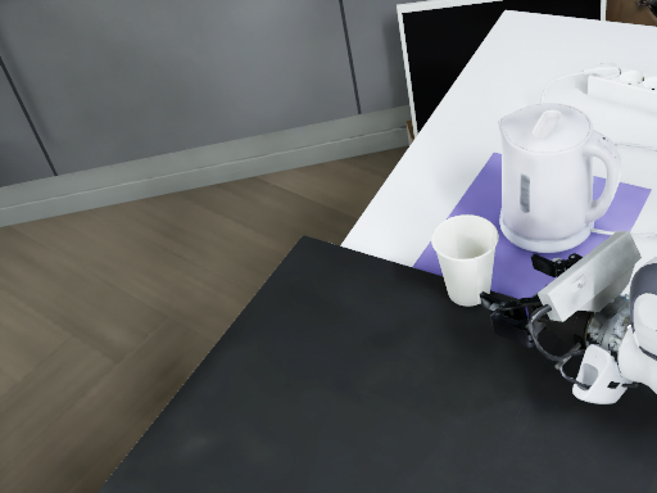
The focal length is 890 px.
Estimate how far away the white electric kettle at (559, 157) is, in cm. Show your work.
Actual span ≈ 19.2 cm
Edge pixels: (557, 102), (563, 237)
Span in pixels = √((563 − 557)² + (237 − 102)²) = 135 px
Distance from the camera = focal length × actual span / span in pixels = 890 × 19.2 / 135 = 126.6 cm
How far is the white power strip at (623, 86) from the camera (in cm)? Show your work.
Actual span ≈ 6.1 cm
Edge pixels: (620, 103), (628, 69)
Span in pixels = √((628 − 620)² + (103 − 69)²) = 35 px
Distance from the camera = focal length × actual span / span in pixels = 890 × 6.1 / 35 = 155.1 cm
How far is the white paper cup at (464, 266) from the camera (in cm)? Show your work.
Actual span ≈ 12.6 cm
Edge pixels: (464, 214), (464, 305)
Span in pixels = 305 − 214 = 91 px
Distance from the camera = focal length × actual span / span in pixels = 890 × 12.6 / 91 = 123.2 cm
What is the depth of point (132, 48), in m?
2.395
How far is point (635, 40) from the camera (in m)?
1.662
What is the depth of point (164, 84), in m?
2.480
